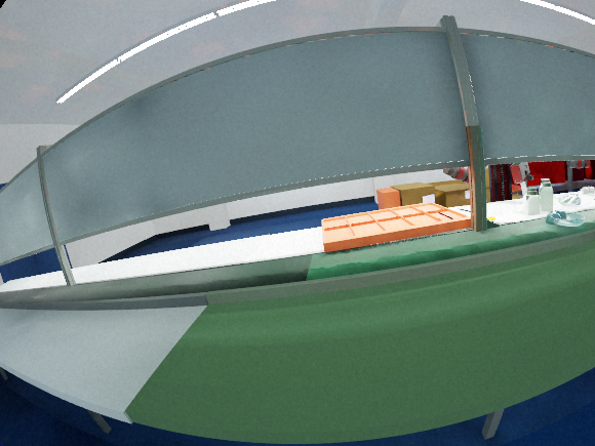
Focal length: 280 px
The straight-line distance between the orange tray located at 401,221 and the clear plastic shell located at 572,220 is 61.2 centimetres.
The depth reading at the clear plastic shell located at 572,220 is 54.5 centimetres.
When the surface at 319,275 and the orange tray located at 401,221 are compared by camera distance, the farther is the orange tray located at 401,221.
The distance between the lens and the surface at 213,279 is 81.1 centimetres.
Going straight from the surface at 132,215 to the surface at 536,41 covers 160.7 centimetres.
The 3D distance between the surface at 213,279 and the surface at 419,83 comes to 85.3 centimetres.
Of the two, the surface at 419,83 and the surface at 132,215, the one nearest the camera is the surface at 419,83.
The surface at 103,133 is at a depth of 87.3 centimetres.
